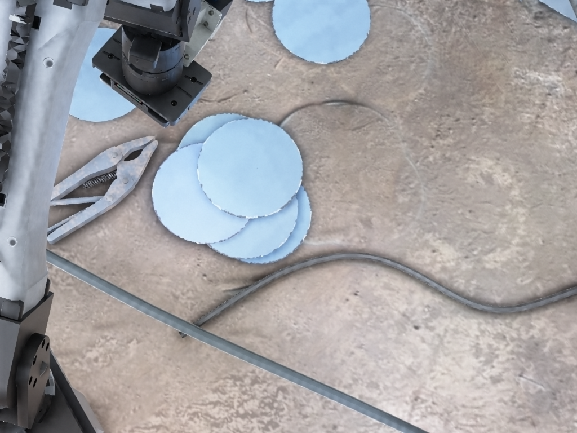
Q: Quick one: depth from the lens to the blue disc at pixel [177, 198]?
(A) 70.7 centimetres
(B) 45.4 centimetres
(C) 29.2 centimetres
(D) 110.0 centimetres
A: D
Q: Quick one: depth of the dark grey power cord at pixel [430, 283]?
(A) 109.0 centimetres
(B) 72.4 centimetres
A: A
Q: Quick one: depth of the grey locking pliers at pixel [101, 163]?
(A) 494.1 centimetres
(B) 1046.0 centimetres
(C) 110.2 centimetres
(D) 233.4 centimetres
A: C
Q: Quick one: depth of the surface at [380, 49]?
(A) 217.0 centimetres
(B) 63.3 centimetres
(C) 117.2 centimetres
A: C
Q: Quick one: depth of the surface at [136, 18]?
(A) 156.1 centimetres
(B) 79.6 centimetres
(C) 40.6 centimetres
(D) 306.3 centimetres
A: B
